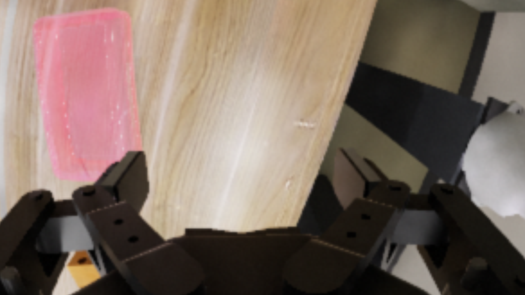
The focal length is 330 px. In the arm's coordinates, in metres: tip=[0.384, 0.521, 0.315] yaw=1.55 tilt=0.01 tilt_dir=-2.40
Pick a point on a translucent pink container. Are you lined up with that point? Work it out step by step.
Translucent pink container: at (99, 89)
Going straight down, the gripper lands at: (240, 78)
Gap right in the image ≈ -0.157 m
Gap up in the image ≈ 0.000 m
Image right, in the arm's axes = (cos(yaw), sin(yaw)) = (cos(1.55), sin(1.55)) = (0.021, 1.000)
Image up, in the arm's axes = (-sin(yaw), cos(yaw)) = (-1.000, 0.021)
Move = gap right * image right + gap up * image up = -0.157 * (0.021, 1.000) + 0.000 * (-1.000, 0.021) = (-0.003, -0.157) m
Goal = tip + move = (0.384, 0.521) + (-0.003, -0.157) = (0.381, 0.364) m
Length of the move = sqrt((-0.003)^2 + (-0.157)^2) = 0.157 m
Lined up (within 0.02 m)? 0.157 >= 0.02, so no
